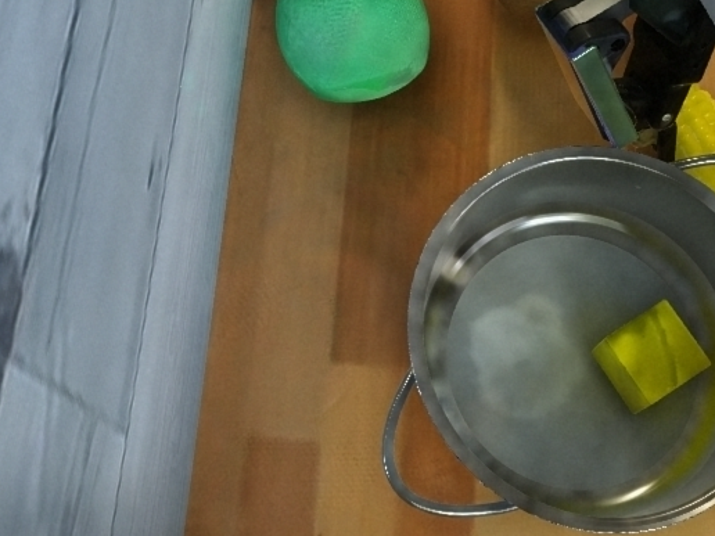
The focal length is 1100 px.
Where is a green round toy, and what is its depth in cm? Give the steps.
Position in the image: (355, 18)
Endpoints: (281, 51), (423, 4)
Size in pixels = sqrt((423 - 281)^2 + (51 - 4)^2) = 150 px
True size: about 6.2 cm
Depth = focal length * true size / size in pixels = 1100 * 6.2 / 150 = 45.5 cm
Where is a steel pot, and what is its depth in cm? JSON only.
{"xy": [518, 324], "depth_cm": 44.7}
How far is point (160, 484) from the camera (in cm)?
36.6
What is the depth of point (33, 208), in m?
0.22
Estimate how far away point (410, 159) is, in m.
0.48
